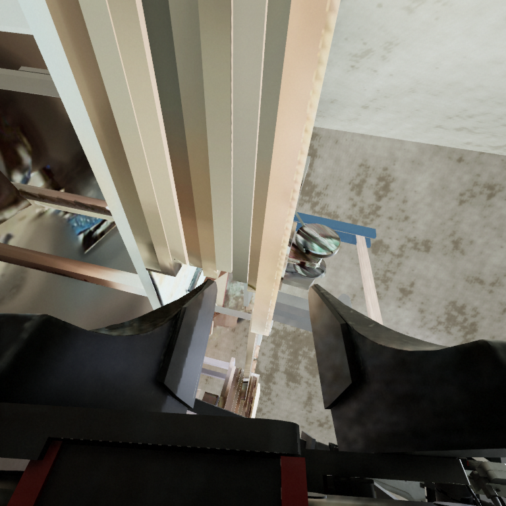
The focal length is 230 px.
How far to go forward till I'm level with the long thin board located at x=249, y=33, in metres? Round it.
0.06 m.
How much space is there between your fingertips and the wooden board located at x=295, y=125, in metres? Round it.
0.09 m.
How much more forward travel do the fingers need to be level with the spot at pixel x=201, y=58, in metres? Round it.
0.07 m.
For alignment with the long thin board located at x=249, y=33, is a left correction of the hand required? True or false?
True.
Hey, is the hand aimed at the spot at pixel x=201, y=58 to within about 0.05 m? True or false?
False.
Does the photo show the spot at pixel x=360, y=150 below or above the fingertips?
Above.
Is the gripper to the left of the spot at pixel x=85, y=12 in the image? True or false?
False.
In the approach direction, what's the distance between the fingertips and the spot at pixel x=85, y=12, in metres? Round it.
0.08 m.
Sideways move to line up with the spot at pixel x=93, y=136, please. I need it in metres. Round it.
Left by 0.12 m.
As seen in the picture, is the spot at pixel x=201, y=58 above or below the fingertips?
Above.
